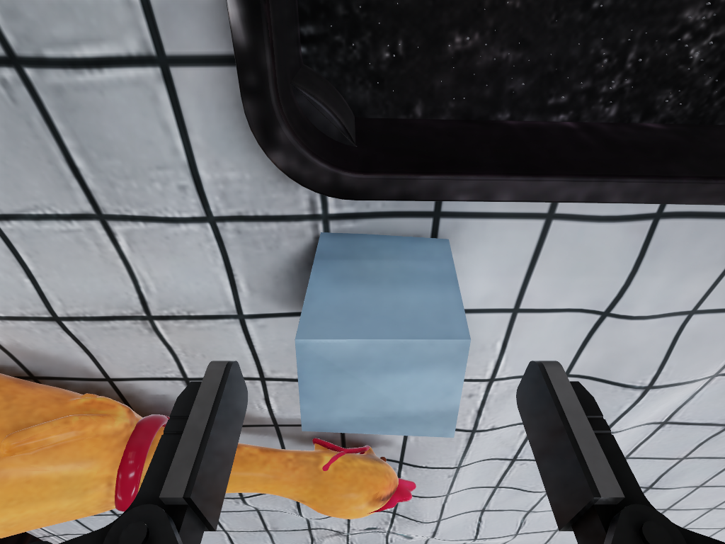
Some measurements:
### Find the real distance, not the image one, between the spot at x=571, y=76 and the light blue cube @ x=401, y=343.
8.1 cm

### Now determine: the spot at x=312, y=75 or the spot at x=10, y=540, which is farther from the camera?
the spot at x=10, y=540

### Report the point-to-point distance between the spot at x=109, y=450 and the spot at x=116, y=450.
0.3 cm

### Of the light blue cube @ x=401, y=343 and the spot at x=116, y=450, which one is farther from the camera?
the spot at x=116, y=450

### distance from camera to the spot at x=83, y=457?
16.8 cm

